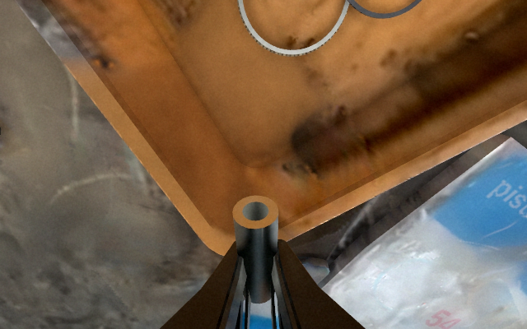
How far to the left or right of where the gripper is pointing is the thin piston ring @ (384, 16)? Give it in centimetres.
6.5 to the right
What advance is still needed to bring the fingertips level with the thin piston ring @ (384, 16)? Give it in centimetres. Leave out the unit.
6.6
Vertically, in the gripper's view, how far is the thin piston ring @ (384, 16) from the jaws' center line? Give it in centimetres.
8.8 up
